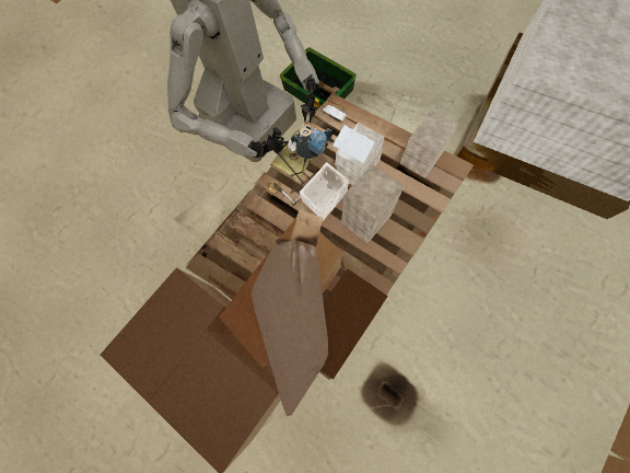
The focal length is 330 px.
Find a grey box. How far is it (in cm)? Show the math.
Location: (430, 147)
Endpoints: (412, 134), (443, 152)
Size in pixels = sqrt((443 - 412)**2 + (152 - 134)**2) = 36 px
Real size ~ 20.3 cm
Distance from the camera = focal length * real size / size in pixels = 330 * 20.3 / 36 = 186.1 cm
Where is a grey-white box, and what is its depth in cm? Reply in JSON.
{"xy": [346, 163], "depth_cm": 176.8}
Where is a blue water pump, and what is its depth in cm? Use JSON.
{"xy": [308, 143], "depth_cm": 185.6}
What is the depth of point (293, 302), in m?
1.420
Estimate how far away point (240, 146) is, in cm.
173.2
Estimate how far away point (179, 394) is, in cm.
139.3
